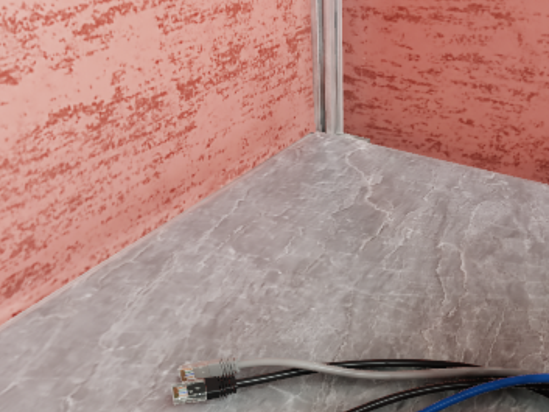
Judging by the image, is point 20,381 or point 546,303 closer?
point 20,381

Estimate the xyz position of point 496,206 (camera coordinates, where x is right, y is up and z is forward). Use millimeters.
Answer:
(232, 0, 706)

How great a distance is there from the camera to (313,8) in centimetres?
87.3

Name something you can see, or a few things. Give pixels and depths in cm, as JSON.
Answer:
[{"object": "gray ethernet cable", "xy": [209, 366], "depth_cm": 49.1}]

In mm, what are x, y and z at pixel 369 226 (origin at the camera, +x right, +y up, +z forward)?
(94, -20, 682)

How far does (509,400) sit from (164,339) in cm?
26.1

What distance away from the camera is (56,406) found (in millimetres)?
490

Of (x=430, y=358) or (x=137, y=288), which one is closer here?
(x=430, y=358)

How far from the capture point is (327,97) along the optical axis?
3.006ft

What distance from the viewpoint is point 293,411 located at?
47.0cm

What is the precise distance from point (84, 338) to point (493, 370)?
0.310 meters

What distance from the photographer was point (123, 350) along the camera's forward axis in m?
0.538

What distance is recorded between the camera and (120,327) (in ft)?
1.848

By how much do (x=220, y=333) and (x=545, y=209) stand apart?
36.7cm

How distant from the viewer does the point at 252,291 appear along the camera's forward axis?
1.954ft

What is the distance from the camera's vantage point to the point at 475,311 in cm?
55.2

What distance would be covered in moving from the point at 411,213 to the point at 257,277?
185 millimetres

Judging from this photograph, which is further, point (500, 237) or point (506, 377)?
point (500, 237)
